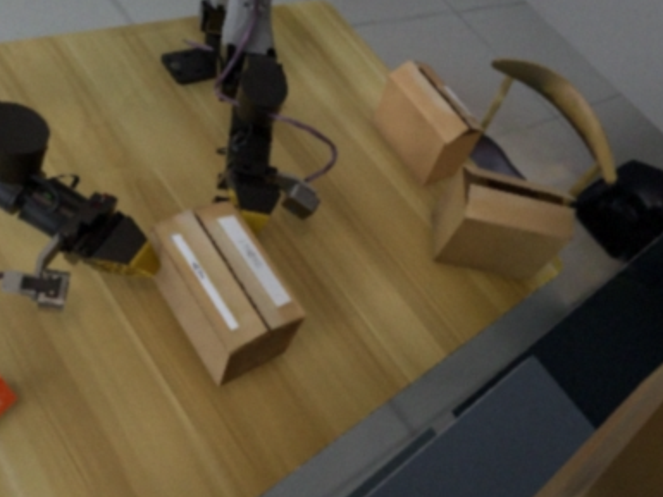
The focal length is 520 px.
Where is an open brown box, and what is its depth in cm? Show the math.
Position in the image: (493, 238)
Opposite edges: (432, 209), (573, 238)
Size in the image = √((573 − 432)² + (238 − 209)²) = 144 px
Real size ≈ 24.1 cm
Depth = focal length × real size ÷ size in the image = 520 × 24.1 ÷ 144 = 87.0 cm
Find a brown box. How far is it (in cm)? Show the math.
Position in the image: (252, 293)
Opposite edges: (179, 213), (268, 361)
Size in the image = √((268 − 179)² + (361 − 213)²) = 173 px
Real size ≈ 20.7 cm
Depth = focal length × real size ÷ size in the image = 520 × 20.7 ÷ 173 = 62.2 cm
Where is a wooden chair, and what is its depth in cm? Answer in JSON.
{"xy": [493, 160], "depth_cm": 155.8}
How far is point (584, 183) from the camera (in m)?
1.394
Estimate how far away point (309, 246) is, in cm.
82.0
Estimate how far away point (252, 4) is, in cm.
66.1
